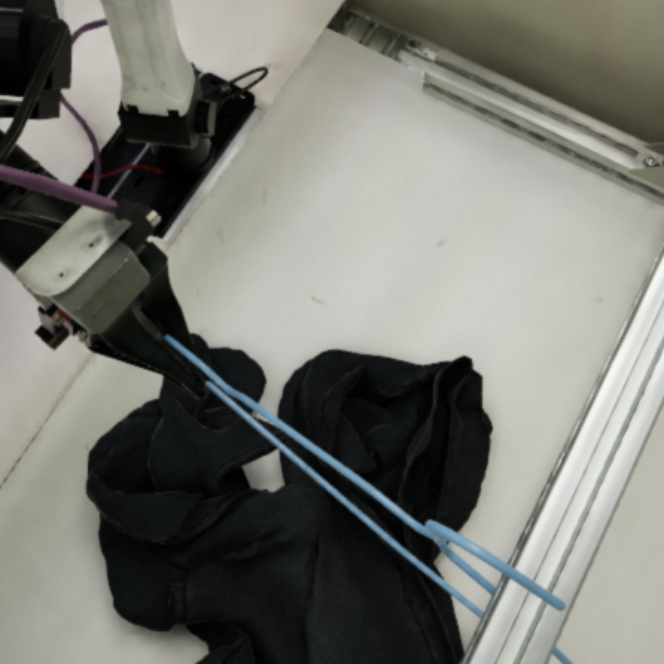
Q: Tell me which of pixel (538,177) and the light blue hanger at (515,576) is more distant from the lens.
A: pixel (538,177)
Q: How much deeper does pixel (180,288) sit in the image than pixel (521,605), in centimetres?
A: 60.7 centimetres
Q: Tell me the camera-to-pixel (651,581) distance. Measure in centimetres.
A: 93.7 centimetres
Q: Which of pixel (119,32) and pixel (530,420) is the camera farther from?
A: pixel (530,420)
